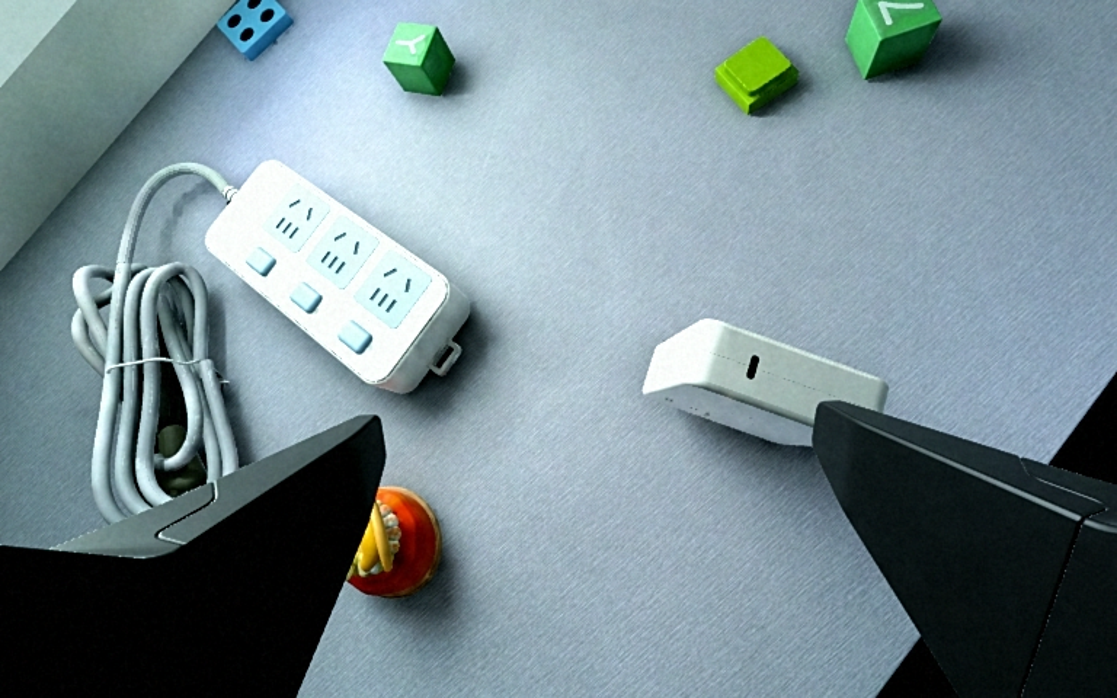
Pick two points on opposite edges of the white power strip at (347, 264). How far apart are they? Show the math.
Real size ≈ 6.9 cm
Edges: (301, 327), (375, 228)
Apparent size = √((375 - 301)² + (327 - 228)²) = 124 px
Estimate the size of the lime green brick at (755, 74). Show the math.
Real size ≈ 3.2 cm
Edges: (739, 51), (773, 98)
Apparent size = √((773 - 739)² + (98 - 51)²) = 58 px
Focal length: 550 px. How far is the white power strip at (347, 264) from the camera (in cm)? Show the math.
Depth = focal length × real size / apparent size = 550 × 6.9 / 124 = 30.6 cm
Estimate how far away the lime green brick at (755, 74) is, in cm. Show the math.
Depth = focal length × real size / apparent size = 550 × 3.2 / 58 = 30.3 cm
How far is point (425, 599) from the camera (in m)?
0.286
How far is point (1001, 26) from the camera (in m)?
0.289
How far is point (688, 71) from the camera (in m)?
0.326
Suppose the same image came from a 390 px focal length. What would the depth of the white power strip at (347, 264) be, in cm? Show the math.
Depth = focal length × real size / apparent size = 390 × 6.9 / 124 = 21.7 cm
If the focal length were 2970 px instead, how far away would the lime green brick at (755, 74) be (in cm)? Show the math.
Depth = focal length × real size / apparent size = 2970 × 3.2 / 58 = 163.9 cm
